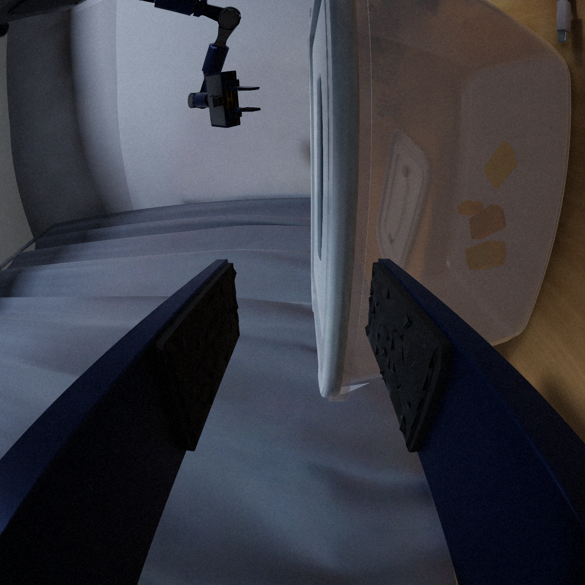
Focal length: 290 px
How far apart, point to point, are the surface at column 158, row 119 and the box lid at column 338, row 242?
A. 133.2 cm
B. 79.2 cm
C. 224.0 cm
A. 133.2 cm
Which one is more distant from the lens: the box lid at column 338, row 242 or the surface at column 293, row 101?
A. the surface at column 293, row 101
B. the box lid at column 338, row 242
A. the surface at column 293, row 101
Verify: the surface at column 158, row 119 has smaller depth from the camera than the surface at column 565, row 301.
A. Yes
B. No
B. No
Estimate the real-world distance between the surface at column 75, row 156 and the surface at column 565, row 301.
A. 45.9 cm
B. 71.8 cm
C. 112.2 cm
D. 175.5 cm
D. 175.5 cm
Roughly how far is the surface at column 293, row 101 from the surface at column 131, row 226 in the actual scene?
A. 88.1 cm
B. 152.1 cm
A. 88.1 cm
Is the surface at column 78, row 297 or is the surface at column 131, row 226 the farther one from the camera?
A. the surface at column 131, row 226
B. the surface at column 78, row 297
A. the surface at column 131, row 226
